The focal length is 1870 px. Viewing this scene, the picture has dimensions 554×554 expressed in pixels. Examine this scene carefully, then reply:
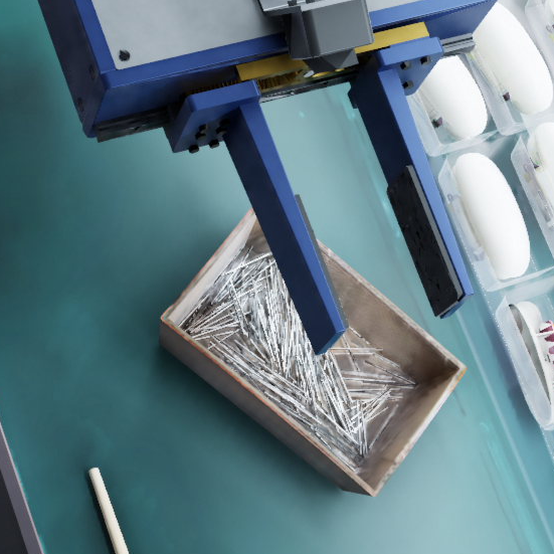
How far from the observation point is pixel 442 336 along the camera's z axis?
890 mm

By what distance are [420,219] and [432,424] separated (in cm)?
23.1

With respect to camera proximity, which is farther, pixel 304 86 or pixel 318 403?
pixel 318 403

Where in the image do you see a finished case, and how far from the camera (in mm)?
(526,87), 895 mm

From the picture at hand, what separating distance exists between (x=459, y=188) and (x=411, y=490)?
5.58 inches

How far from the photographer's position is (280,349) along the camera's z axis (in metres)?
0.859

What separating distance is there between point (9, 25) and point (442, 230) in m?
0.313

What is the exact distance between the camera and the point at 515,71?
895 millimetres

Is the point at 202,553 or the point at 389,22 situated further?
the point at 202,553

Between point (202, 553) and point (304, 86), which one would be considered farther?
point (202, 553)

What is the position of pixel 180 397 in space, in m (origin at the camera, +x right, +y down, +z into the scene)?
(-0.044, 0.055, 0.848)

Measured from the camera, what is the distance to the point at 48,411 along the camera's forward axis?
83.1cm

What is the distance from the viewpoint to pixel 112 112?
655mm

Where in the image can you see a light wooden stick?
(103, 499)

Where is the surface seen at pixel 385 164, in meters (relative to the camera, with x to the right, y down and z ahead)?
(0.040, -0.041, 0.684)

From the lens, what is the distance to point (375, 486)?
82.1cm

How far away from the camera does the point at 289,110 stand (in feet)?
2.982

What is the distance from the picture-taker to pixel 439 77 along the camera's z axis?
0.878 m

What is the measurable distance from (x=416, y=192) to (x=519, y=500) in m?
0.259
